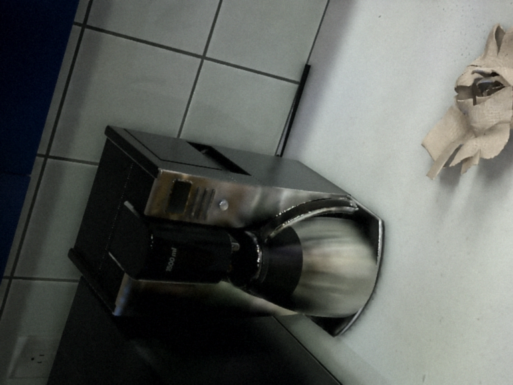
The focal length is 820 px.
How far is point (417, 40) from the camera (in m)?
1.244
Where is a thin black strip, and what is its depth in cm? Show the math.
Position in the image: (301, 88)
Endpoints: (279, 155), (308, 64)
Span in pixels = √((308 − 279)² + (155 − 64)²) = 96 px
Actual span ≈ 16.9 cm
Depth = focal length × actual span ÷ span in pixels = 820 × 16.9 ÷ 96 = 144.4 cm
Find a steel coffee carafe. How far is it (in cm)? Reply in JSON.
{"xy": [345, 268], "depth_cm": 118.7}
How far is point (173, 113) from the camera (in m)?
1.313
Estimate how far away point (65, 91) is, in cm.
119.4
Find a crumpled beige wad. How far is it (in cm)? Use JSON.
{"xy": [485, 128], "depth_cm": 103.7}
